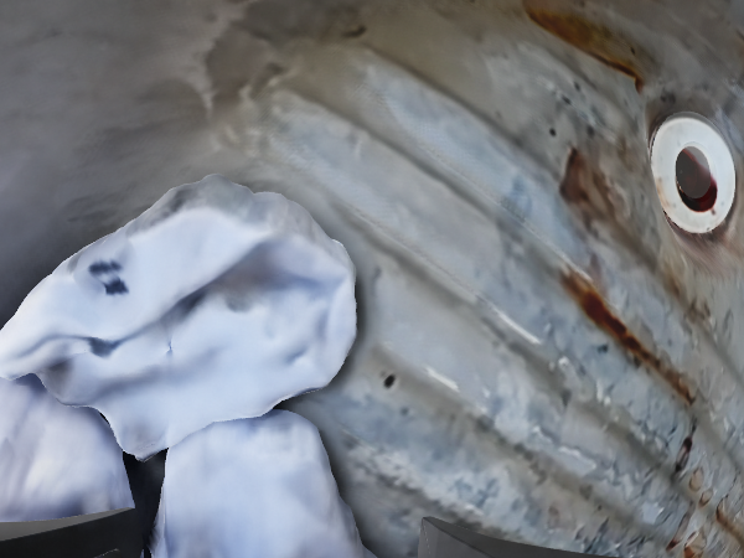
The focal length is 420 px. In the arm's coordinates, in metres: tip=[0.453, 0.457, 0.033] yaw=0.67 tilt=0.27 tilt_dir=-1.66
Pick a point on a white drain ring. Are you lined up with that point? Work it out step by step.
White drain ring: pixel (708, 216)
Spot straight below the gripper: (279, 529)
Gap right in the image ≈ 0.197 m
Gap up in the image ≈ 0.095 m
Image right, in the arm's axes = (cos(yaw), sin(yaw)) = (cos(0.67), sin(0.67)) = (0.784, 0.621)
Image up, in the arm's axes = (-sin(yaw), cos(yaw)) = (-0.621, 0.784)
Move = gap right × image right + gap up × image up = 0.197 × (0.784, 0.621) + 0.095 × (-0.621, 0.784) = (0.095, 0.197) m
New position = tip + move = (0.453, 0.457) + (0.095, 0.197) = (0.548, 0.654) m
Length of the move = √(0.095² + 0.197²) = 0.219 m
Lined up (within 0.02 m)? 0.219 ≥ 0.02, so no
